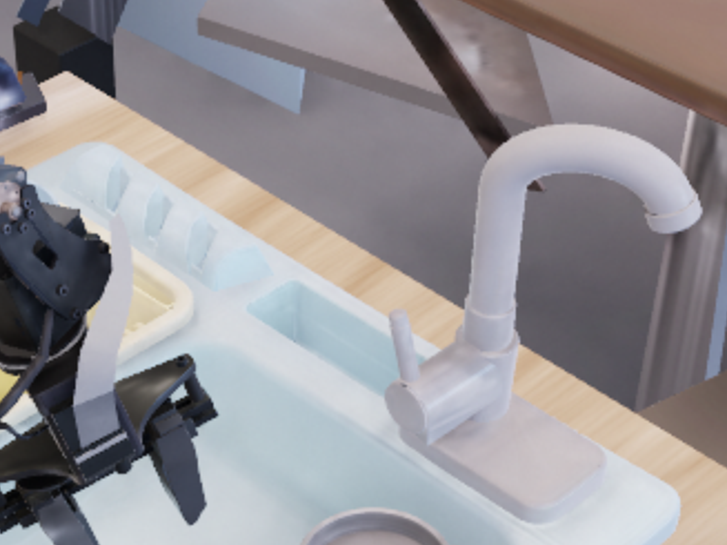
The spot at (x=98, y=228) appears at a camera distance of 966 mm.
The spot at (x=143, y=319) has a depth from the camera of 934 mm.
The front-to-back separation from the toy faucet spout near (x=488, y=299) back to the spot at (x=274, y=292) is 127 mm.
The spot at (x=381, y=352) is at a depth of 932 mm.
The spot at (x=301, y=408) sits 895 mm from the camera.
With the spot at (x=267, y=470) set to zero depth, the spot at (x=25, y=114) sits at 287 mm.
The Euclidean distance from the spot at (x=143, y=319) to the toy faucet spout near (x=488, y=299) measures 194 mm.
